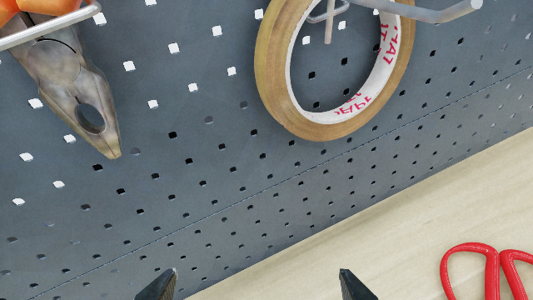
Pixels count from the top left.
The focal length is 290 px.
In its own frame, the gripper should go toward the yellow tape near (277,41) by zero inches to the right and three inches up.
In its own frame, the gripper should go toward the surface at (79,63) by three inches to the left and three inches up.
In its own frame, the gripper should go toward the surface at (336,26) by two inches to the right and three inches up.
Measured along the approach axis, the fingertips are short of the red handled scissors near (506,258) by four inches.
